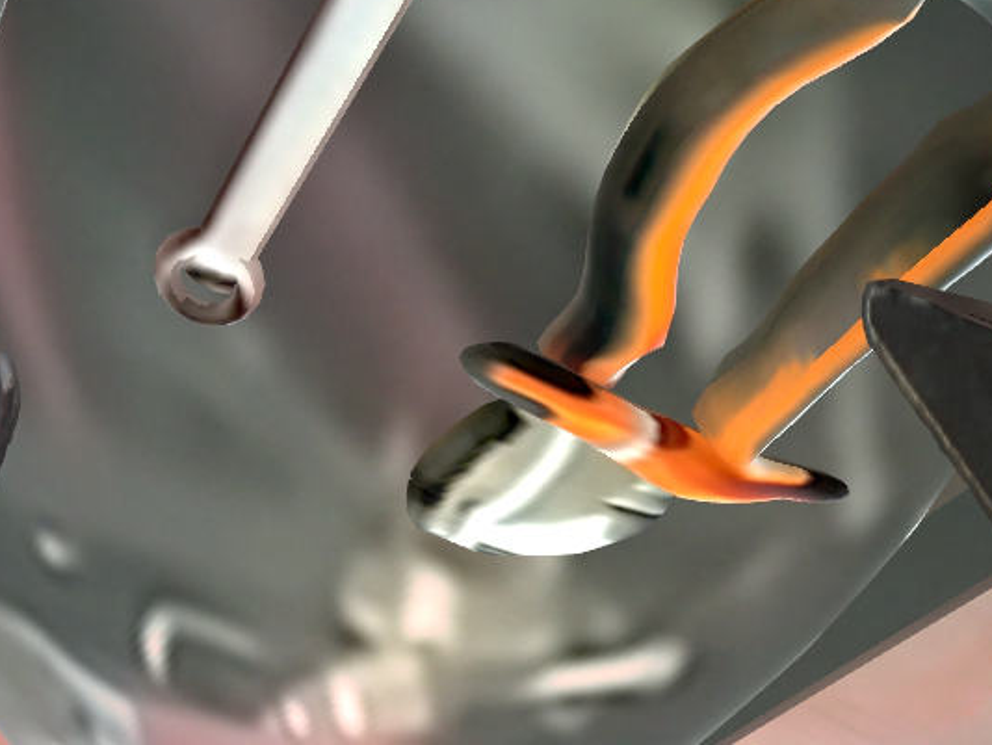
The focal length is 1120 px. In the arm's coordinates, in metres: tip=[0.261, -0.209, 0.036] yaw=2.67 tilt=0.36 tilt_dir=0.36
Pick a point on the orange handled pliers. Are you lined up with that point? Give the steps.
Orange handled pliers: at (476, 495)
Spot straight below the gripper: (520, 6)
Offset right in the image ≈ -0.010 m
Offset up in the image ≈ -0.128 m
Image right, in the arm's axes = (cos(yaw), sin(yaw)) = (cos(2.67), sin(2.67)) = (-0.891, 0.454)
Image up, in the arm's axes = (-sin(yaw), cos(yaw)) = (-0.454, -0.891)
Move = offset right · image right + offset up · image up = -0.010 · (-0.891, 0.454) + (-0.128) · (-0.454, -0.891) = (0.067, 0.110) m
Goal = tip + move = (0.261, -0.209) + (0.067, 0.110) = (0.328, -0.099) m
Distance to move = √(0.067² + 0.110²) = 0.129 m
Lined up (within 0.02 m)? 0.129 ≥ 0.02, so no
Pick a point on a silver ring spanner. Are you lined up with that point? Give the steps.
Silver ring spanner: at (255, 197)
Spot straight below the gripper: (520, 6)
Offset right in the image ≈ -0.056 m
Offset up in the image ≈ -0.042 m
Image right, in the arm's axes = (cos(yaw), sin(yaw)) = (cos(2.67), sin(2.67)) = (-0.891, 0.454)
Image up, in the arm's axes = (-sin(yaw), cos(yaw)) = (-0.454, -0.891)
Move = offset right · image right + offset up · image up = -0.056 · (-0.891, 0.454) + (-0.042) · (-0.454, -0.891) = (0.069, 0.012) m
Goal = tip + move = (0.261, -0.209) + (0.069, 0.012) = (0.330, -0.197) m
Distance to move = √(0.069² + 0.012²) = 0.070 m
Lined up (within 0.02 m)? 0.070 ≥ 0.02, so no
